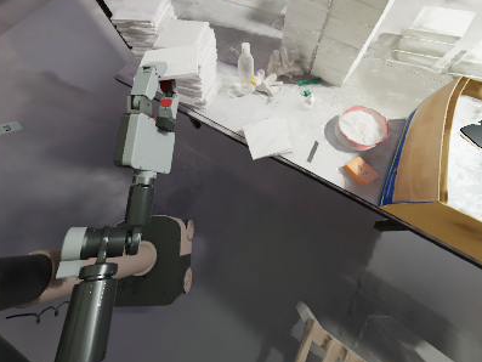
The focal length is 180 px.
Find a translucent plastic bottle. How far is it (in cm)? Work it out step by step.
Location: (247, 68)
Endpoints: (245, 57), (247, 93)
Span in pixels = √((247 - 245)² + (93 - 57)²) = 36 px
Physical span ≈ 14.9 cm
Distance from the camera = focal length × physical span / span in pixels = 180 × 14.9 / 36 = 74.5 cm
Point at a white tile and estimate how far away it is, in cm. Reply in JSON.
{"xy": [176, 67], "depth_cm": 44.8}
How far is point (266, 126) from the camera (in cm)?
71.7
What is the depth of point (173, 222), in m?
1.180
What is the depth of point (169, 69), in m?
0.444
